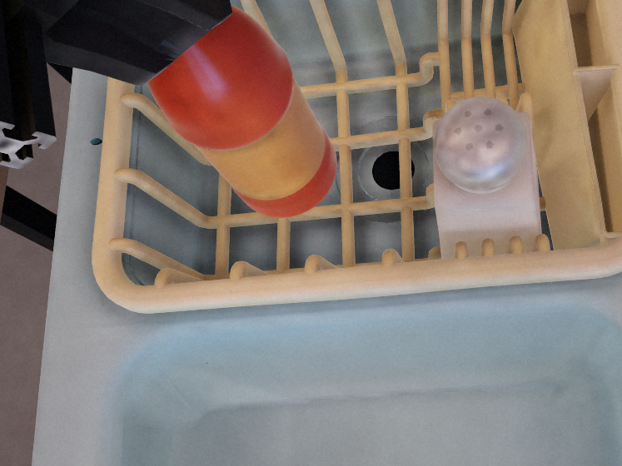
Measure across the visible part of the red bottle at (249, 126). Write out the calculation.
Real span ≈ 3.1 cm
Edge pixels: (211, 163), (297, 82)
Apparent span = sqrt((297 - 211)^2 + (163 - 82)^2) = 118 px
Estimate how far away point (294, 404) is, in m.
0.307
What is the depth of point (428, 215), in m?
0.318
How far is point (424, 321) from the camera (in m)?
0.257
